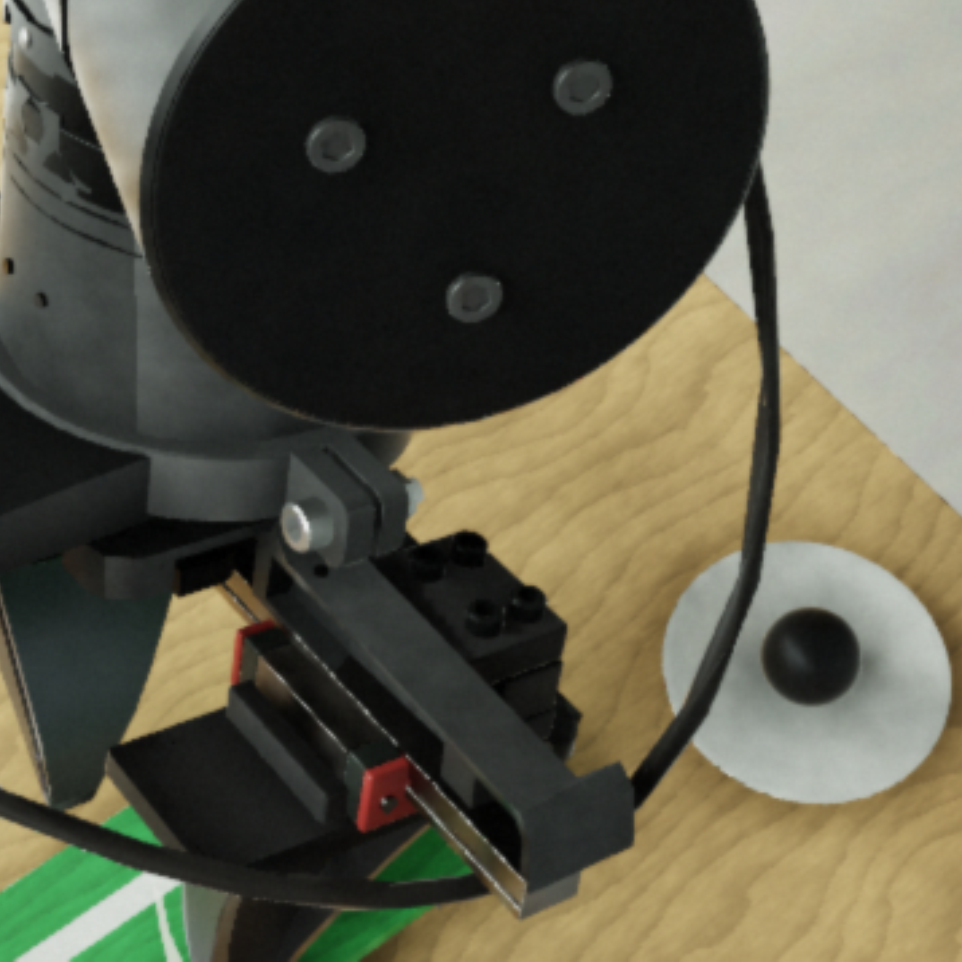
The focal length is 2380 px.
the marble - width ... 18 mm
